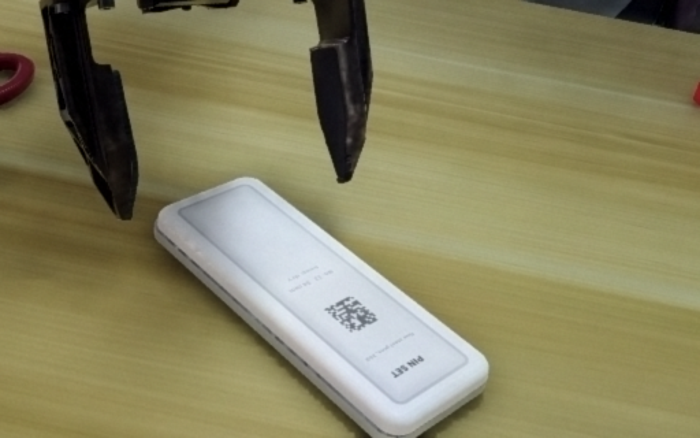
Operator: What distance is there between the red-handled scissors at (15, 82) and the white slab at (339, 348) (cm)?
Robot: 20.8 cm.
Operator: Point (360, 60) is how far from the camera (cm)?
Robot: 36.7 cm.
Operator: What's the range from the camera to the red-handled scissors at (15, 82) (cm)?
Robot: 42.6 cm.
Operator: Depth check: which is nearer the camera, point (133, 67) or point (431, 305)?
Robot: Point (431, 305).
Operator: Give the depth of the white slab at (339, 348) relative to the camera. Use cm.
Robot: 31.3 cm.
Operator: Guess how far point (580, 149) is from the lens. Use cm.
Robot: 45.9 cm.
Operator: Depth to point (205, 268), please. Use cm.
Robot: 34.3 cm.
